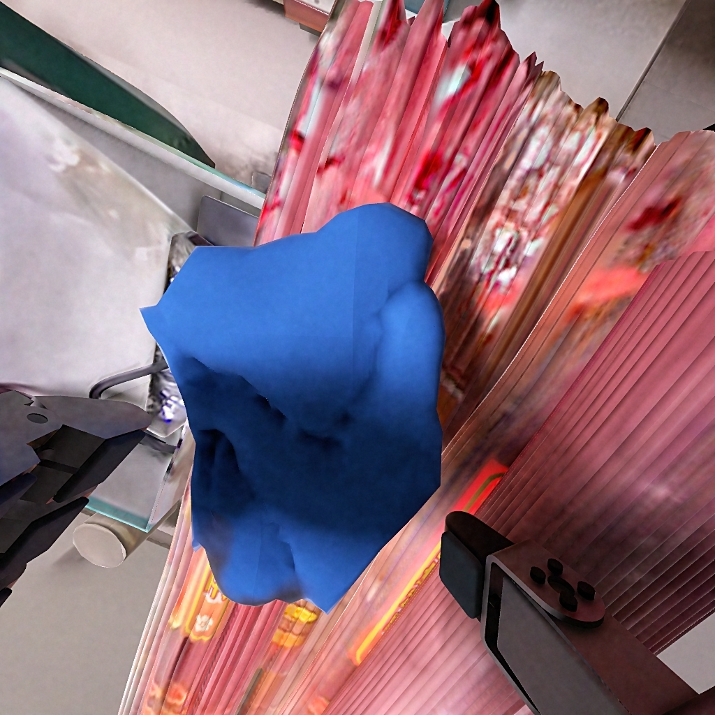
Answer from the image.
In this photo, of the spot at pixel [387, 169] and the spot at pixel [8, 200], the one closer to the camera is the spot at pixel [387, 169].
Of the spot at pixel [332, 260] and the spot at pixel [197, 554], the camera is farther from the spot at pixel [197, 554].
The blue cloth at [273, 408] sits 4.0 in from the camera.
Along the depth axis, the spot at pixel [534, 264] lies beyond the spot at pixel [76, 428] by 3.2 in.
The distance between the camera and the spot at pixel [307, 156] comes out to 5.9 in.
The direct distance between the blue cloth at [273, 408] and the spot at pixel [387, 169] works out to 4.3 in.
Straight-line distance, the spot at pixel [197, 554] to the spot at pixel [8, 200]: 15.0 in.
